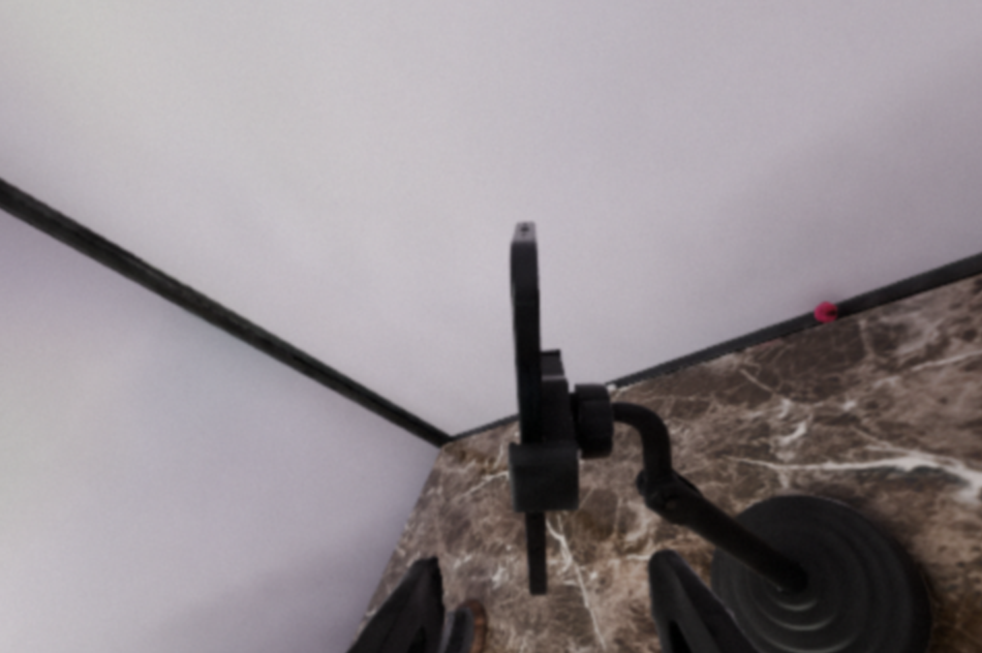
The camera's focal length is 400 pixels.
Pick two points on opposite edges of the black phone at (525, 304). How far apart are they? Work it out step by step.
Real size ~ 7.5 cm
Edges: (521, 221), (532, 441)
Size in pixels = sqrt((532 - 521)**2 + (441 - 221)**2) = 220 px
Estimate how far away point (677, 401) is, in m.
0.416
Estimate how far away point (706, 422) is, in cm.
37.2
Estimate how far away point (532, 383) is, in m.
0.119
